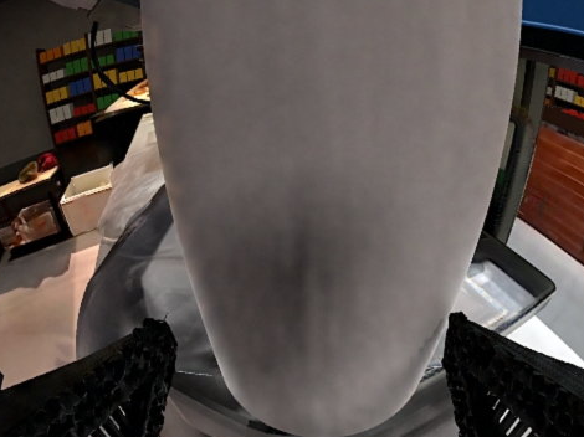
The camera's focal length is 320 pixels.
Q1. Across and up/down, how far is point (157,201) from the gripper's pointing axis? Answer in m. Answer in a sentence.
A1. You'd move 0.164 m left and 0.033 m down.

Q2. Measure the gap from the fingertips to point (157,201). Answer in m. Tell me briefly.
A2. 0.292 m away.

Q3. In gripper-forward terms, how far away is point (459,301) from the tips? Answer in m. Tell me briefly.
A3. 0.085 m forward.

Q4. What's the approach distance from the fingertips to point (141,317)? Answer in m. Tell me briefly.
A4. Roughly 0.070 m ahead of the tips.

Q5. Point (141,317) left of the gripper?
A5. Yep.

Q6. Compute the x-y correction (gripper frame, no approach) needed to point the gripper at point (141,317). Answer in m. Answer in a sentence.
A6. The gripper should go 0.107 m left and 0.054 m down.

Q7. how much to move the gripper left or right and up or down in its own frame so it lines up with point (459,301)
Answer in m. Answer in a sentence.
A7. It's 0.105 m right and 0.053 m down.

